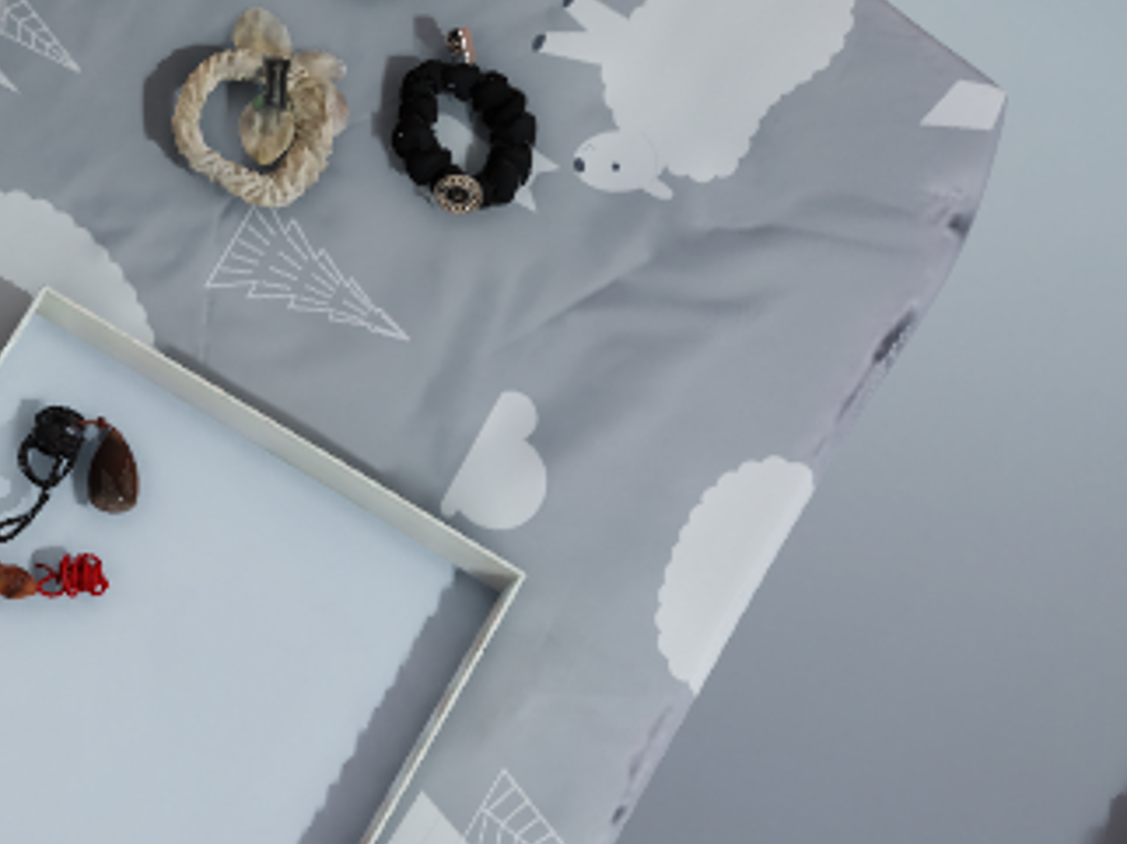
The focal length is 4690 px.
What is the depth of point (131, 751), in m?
1.968
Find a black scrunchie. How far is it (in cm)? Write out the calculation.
Pixel: (467, 85)
Edges: (409, 72), (522, 185)
Apparent size = sqrt((522 - 409)^2 + (185 - 72)^2) = 160 px
Real size: about 7.1 cm
Distance = focal length * real size / apparent size = 4690 * 7.1 / 160 = 208.1 cm
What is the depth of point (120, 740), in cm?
196.9
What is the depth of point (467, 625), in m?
2.004
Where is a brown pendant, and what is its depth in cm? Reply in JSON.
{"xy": [54, 436], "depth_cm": 198.6}
